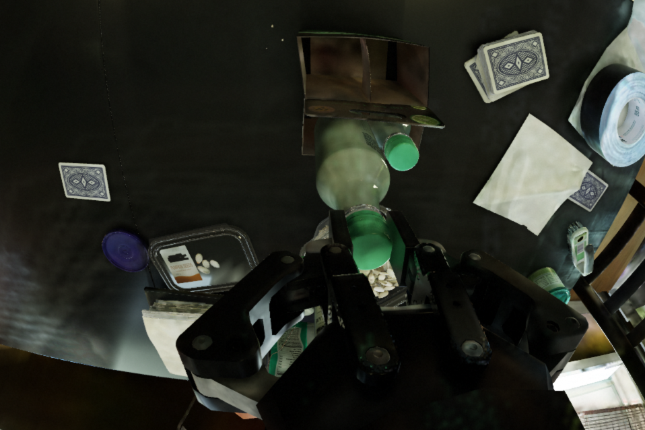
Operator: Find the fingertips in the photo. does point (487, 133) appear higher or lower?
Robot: higher
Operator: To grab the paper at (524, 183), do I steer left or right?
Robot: right
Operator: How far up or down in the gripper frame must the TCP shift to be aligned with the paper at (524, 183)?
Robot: 6.5 centimetres down
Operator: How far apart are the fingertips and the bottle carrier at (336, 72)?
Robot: 26.6 centimetres
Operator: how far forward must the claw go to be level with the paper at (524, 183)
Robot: 27.4 centimetres
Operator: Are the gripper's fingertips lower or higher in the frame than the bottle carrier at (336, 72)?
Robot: lower
